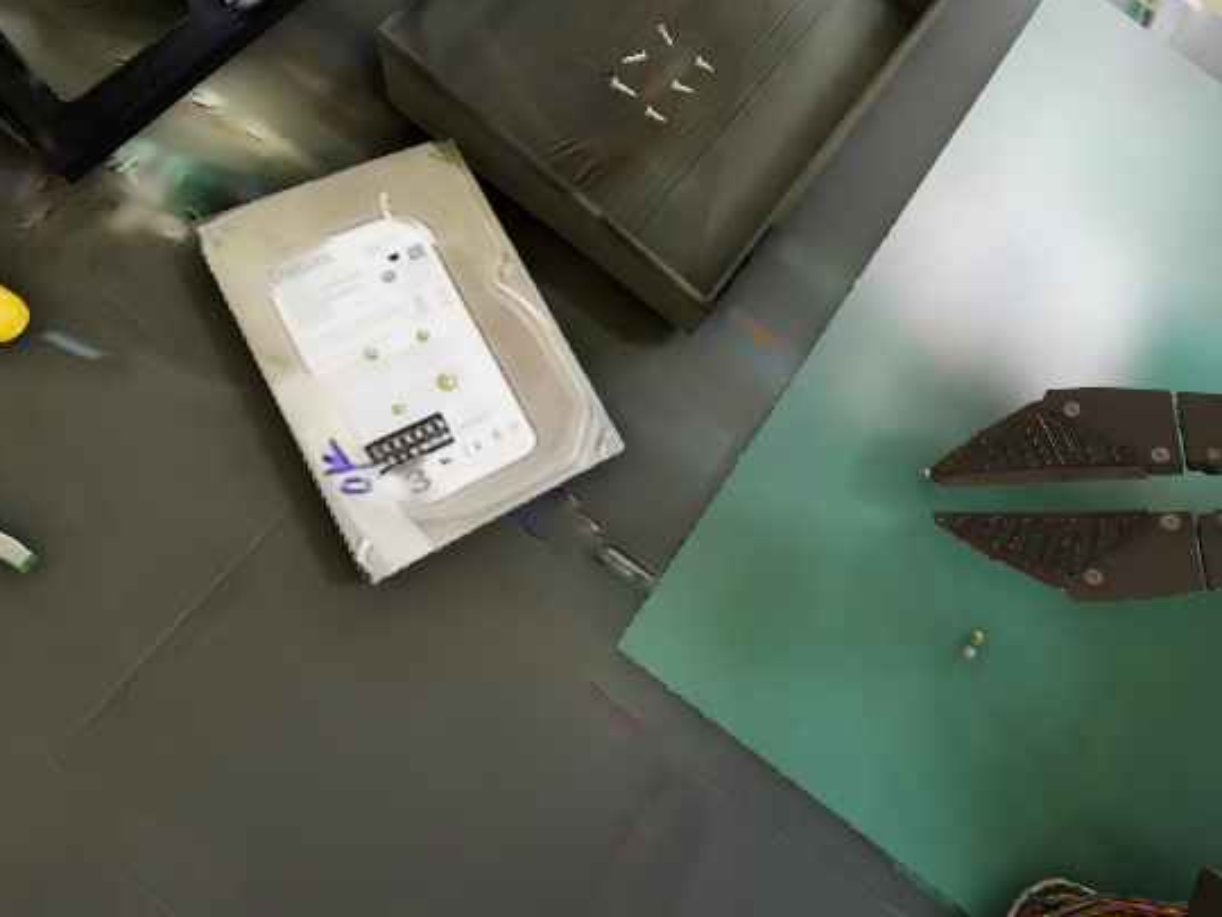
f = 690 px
4 centimeters: is the silver hard drive at x=422, y=216 wider than that? Reply YES or NO. YES
how big is the silver hard drive at x=422, y=216 lengthwise
A rough figure will do. 14 centimeters
